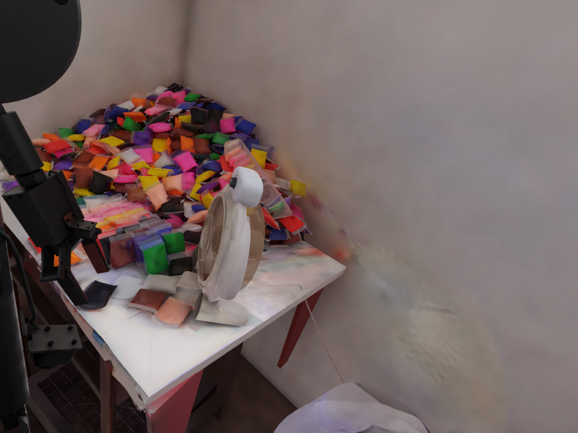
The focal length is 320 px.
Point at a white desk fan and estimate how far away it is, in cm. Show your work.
Position in the image: (244, 225)
Edge pixels: (213, 321), (245, 167)
Size in pixels = sqrt((245 - 213)^2 + (321 - 167)^2) = 157 px
True size ≈ 30.3 cm
Depth = focal length * true size / size in pixels = 320 * 30.3 / 157 = 61.8 cm
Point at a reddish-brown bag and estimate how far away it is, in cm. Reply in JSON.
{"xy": [152, 301], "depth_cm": 63.6}
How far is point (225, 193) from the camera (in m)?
0.63
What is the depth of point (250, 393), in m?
1.33
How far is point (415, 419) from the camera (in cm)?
68.6
